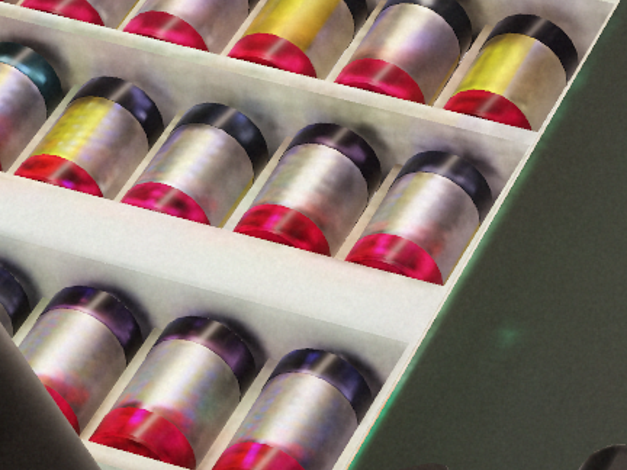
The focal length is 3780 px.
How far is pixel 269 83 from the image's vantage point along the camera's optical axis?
0.72m

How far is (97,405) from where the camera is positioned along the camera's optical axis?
66.6 cm

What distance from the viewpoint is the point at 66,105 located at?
0.73 metres

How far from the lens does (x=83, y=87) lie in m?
0.72

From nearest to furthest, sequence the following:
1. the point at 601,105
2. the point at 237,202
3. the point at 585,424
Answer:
the point at 585,424, the point at 601,105, the point at 237,202

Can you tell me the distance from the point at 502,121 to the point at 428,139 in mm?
15

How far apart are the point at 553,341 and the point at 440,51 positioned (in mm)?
157

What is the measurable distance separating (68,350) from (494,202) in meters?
0.10

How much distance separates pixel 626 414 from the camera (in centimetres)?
57.5

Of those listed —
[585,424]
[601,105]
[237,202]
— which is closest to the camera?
[585,424]

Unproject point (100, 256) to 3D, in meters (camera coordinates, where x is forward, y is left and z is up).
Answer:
(0.679, 0.038, -0.004)

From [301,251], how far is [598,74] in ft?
0.23

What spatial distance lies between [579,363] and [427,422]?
27 mm

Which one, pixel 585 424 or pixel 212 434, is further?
pixel 212 434

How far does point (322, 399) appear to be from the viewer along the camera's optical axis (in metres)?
0.65

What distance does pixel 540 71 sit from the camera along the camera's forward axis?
28.63 inches

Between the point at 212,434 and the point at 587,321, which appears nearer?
the point at 587,321

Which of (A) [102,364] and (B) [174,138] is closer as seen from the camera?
(A) [102,364]

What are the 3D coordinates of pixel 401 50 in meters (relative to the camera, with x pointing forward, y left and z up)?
(0.730, -0.017, 0.036)

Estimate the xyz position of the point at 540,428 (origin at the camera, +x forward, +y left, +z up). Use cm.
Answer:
(57.3, -3.4, -2.9)

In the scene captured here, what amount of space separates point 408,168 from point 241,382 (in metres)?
0.06

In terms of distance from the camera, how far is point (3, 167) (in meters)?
0.72

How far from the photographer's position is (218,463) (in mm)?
644
